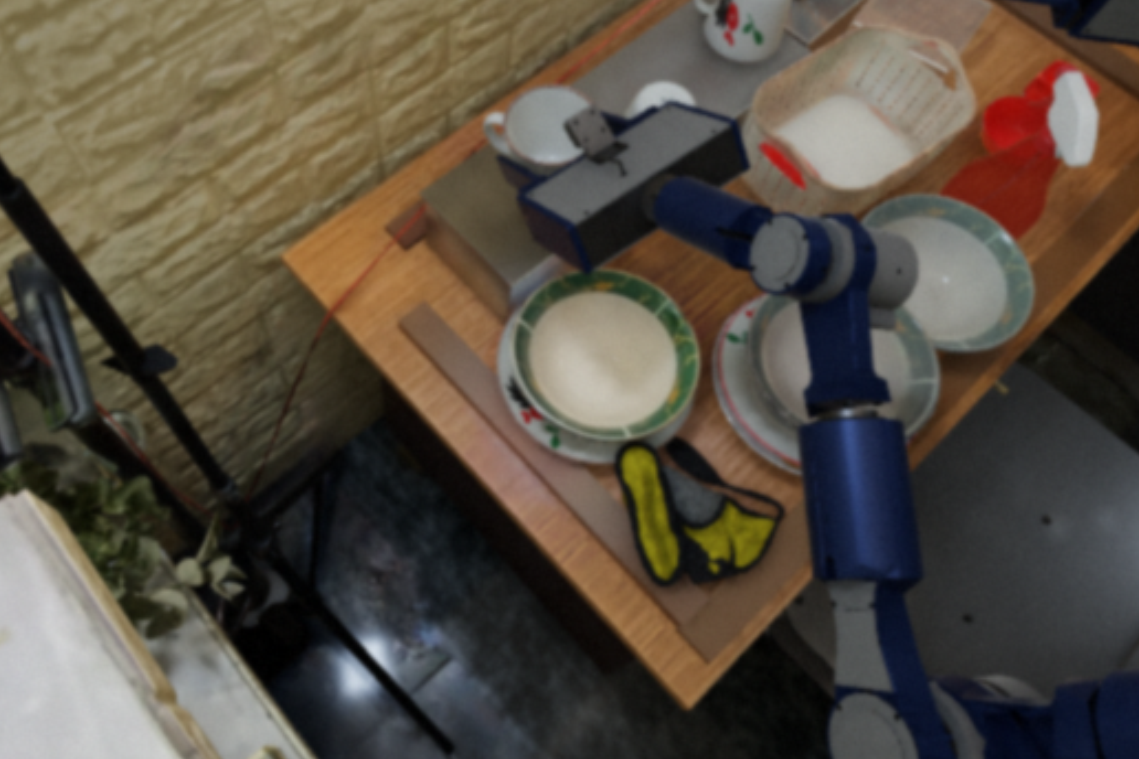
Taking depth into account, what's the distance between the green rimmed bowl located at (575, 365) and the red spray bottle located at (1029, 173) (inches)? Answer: 18.6 in
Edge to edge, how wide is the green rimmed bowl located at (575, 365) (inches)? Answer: 6.9 in
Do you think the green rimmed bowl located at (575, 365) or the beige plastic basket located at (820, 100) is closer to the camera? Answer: The green rimmed bowl
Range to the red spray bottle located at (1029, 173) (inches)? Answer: 36.1 in
